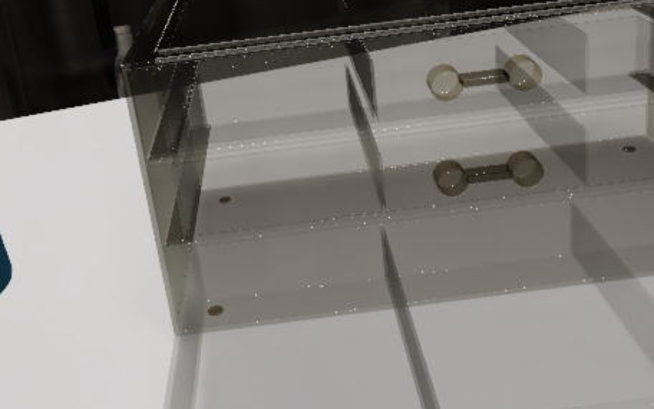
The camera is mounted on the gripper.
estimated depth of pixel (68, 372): 0.30 m
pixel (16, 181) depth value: 0.48 m
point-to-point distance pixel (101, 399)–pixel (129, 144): 0.25 m
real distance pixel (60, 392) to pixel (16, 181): 0.22 m
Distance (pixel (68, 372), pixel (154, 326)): 0.04 m
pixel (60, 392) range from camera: 0.29 m
